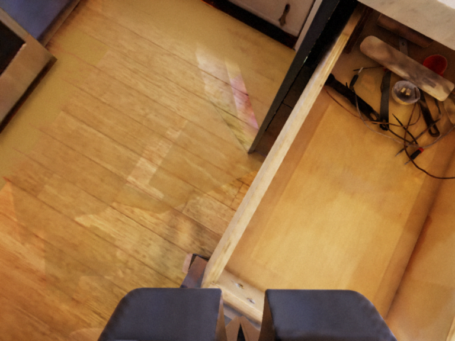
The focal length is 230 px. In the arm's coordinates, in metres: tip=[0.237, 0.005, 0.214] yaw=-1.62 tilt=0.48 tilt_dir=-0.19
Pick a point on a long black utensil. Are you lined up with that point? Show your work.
Long black utensil: pixel (339, 86)
Spot straight below the gripper: (228, 256)
Error right in the image ≈ 0.180 m
Error up in the image ≈ 0.262 m
Image right, in the arm's axes = (cos(yaw), sin(yaw)) = (cos(-1.62), sin(-1.62)) = (-0.049, -0.999)
Image up, in the arm's axes = (-sin(yaw), cos(yaw)) = (0.999, -0.049)
Move = error right * image right + error up * image up = 0.180 * (-0.049, -0.999) + 0.262 * (0.999, -0.049) = (0.253, -0.193) m
Target = tip + move = (0.237, 0.005) + (0.253, -0.193) = (0.490, -0.188) m
Distance to move = sqrt(0.253^2 + (-0.193)^2) = 0.318 m
Lined up (within 0.02 m)? 0.318 >= 0.02, so no
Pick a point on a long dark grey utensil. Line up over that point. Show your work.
Long dark grey utensil: pixel (385, 109)
Spot straight below the gripper: (228, 256)
Error right in the image ≈ 0.258 m
Error up in the image ≈ 0.227 m
Image right, in the arm's axes = (cos(yaw), sin(yaw)) = (cos(-1.62), sin(-1.62)) = (-0.049, -0.999)
Image up, in the arm's axes = (-sin(yaw), cos(yaw)) = (0.999, -0.049)
Move = error right * image right + error up * image up = 0.258 * (-0.049, -0.999) + 0.227 * (0.999, -0.049) = (0.214, -0.269) m
Target = tip + move = (0.237, 0.005) + (0.214, -0.269) = (0.451, -0.264) m
Distance to move = sqrt(0.214^2 + (-0.269)^2) = 0.344 m
Lined up to begin with (within 0.02 m)? 0.344 >= 0.02, so no
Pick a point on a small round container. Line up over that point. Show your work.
Small round container: pixel (407, 97)
Spot straight below the gripper: (228, 256)
Error right in the image ≈ 0.296 m
Error up in the image ≈ 0.249 m
Image right, in the arm's axes = (cos(yaw), sin(yaw)) = (cos(-1.62), sin(-1.62)) = (-0.049, -0.999)
Image up, in the arm's axes = (-sin(yaw), cos(yaw)) = (0.999, -0.049)
Move = error right * image right + error up * image up = 0.296 * (-0.049, -0.999) + 0.249 * (0.999, -0.049) = (0.234, -0.308) m
Target = tip + move = (0.237, 0.005) + (0.234, -0.308) = (0.471, -0.303) m
Distance to move = sqrt(0.234^2 + (-0.308)^2) = 0.387 m
Lined up to begin with (within 0.02 m)? 0.387 >= 0.02, so no
